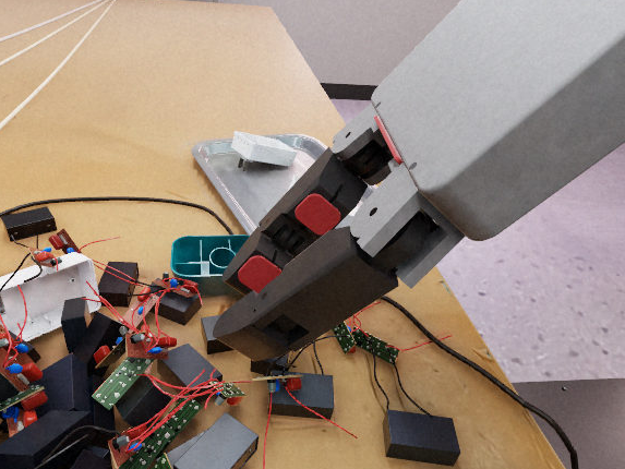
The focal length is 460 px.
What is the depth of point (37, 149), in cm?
67.9
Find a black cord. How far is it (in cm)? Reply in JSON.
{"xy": [406, 313], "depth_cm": 44.3}
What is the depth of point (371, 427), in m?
0.343
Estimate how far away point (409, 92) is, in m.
0.305
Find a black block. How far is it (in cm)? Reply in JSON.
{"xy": [441, 443], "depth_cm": 31.6}
